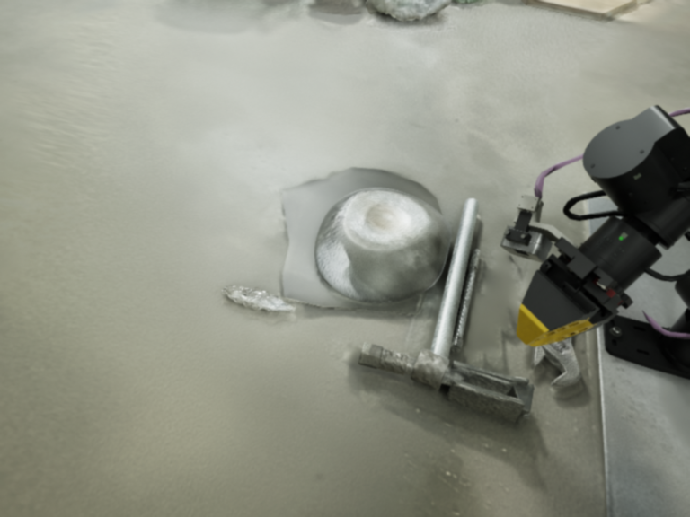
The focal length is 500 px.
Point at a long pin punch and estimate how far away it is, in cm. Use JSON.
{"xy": [461, 319], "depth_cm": 66.0}
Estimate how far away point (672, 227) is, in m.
0.441
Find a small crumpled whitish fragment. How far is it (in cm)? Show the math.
Position in the image: (241, 295)
Opposite edges: (222, 289), (295, 308)
Size in the image = sqrt((295 - 222)**2 + (308 - 289)**2) = 75 px
Physical size ~ 10.2 cm
Distance from the camera = focal length * physical size / size in the image = 500 * 10.2 / 75 = 68.0 cm
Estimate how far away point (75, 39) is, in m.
1.223
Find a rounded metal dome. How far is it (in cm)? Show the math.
Position in the image: (401, 243)
Opposite edges: (318, 230), (445, 262)
Size in the image = sqrt((445 - 318)**2 + (262 - 230)**2) = 131 px
Physical size ~ 18.9 cm
Distance from the camera = focal length * physical size / size in the image = 500 * 18.9 / 131 = 72.1 cm
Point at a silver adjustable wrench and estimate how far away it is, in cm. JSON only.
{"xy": [572, 372], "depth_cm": 61.3}
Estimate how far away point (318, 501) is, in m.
0.495
